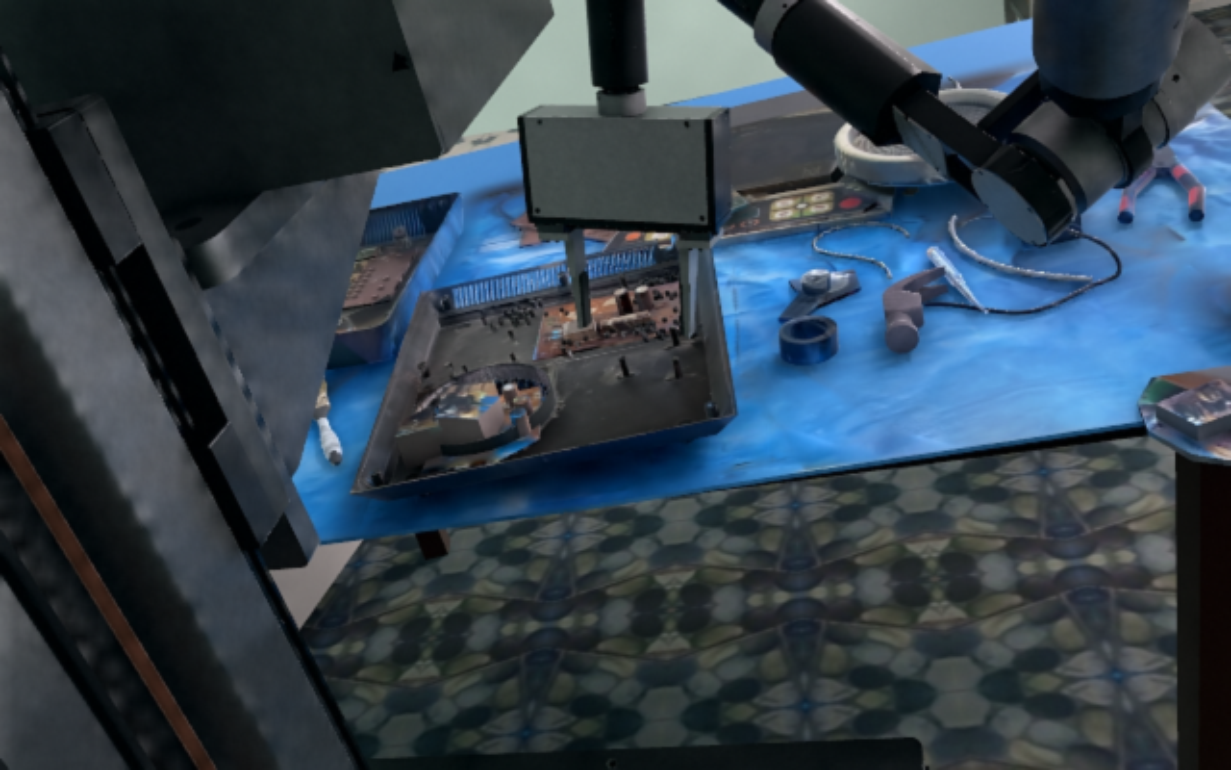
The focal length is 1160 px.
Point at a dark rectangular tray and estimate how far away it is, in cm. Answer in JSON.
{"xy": [495, 339], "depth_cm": 113.4}
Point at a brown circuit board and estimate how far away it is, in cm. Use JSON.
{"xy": [464, 410], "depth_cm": 94.6}
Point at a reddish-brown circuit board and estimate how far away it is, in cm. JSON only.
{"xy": [387, 272], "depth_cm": 136.5}
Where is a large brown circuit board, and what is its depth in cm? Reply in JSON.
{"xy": [622, 310], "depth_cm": 109.4}
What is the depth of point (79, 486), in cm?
33.5
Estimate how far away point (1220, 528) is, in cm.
85.9
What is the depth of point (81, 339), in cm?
32.5
